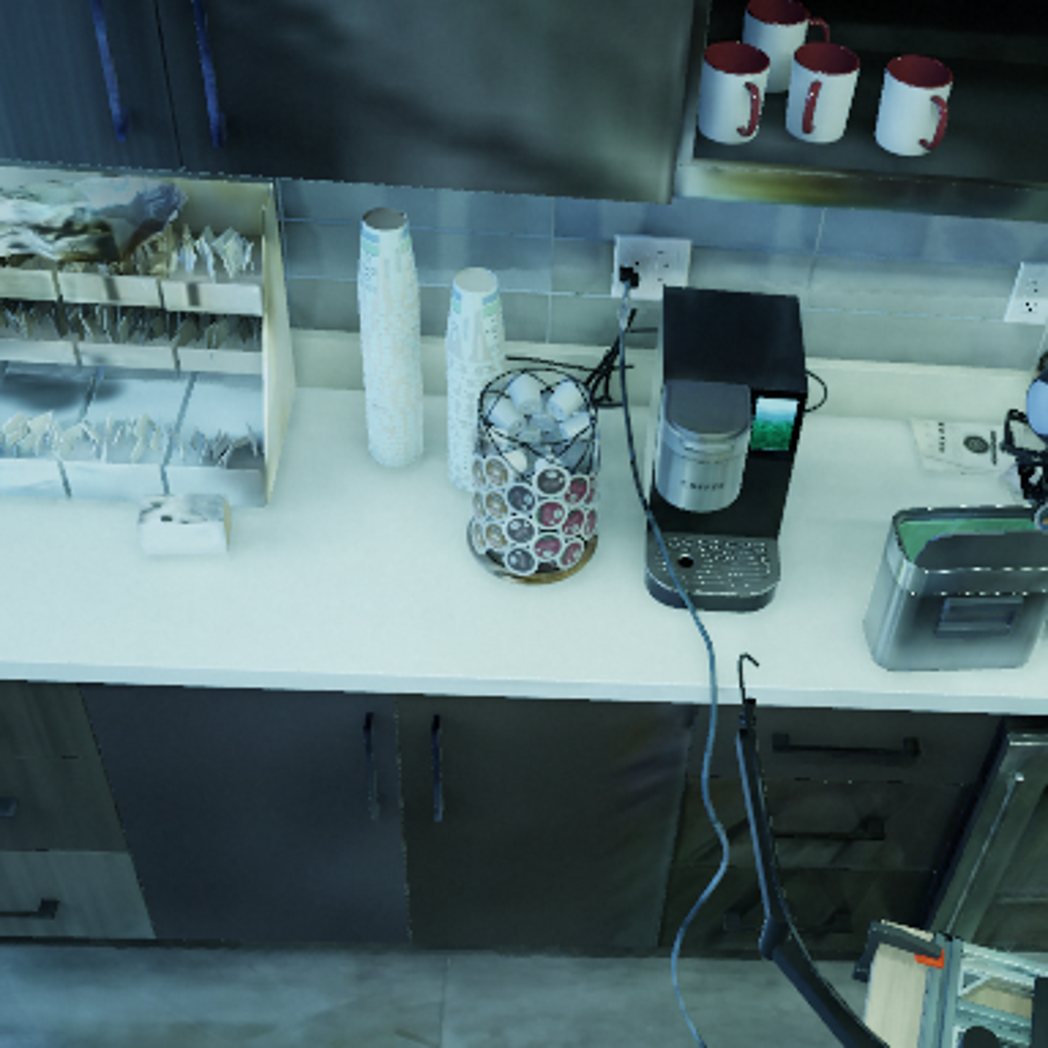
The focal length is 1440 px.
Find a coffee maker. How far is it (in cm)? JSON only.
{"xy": [730, 457], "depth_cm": 190.5}
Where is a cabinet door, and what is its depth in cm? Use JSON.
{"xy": [607, 776], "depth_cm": 217.3}
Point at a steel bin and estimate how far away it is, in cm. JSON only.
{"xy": [989, 593], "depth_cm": 196.0}
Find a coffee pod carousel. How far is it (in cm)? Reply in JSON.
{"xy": [536, 503], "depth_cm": 197.7}
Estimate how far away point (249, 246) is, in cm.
206.6
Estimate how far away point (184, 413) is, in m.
2.233
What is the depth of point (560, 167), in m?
1.723
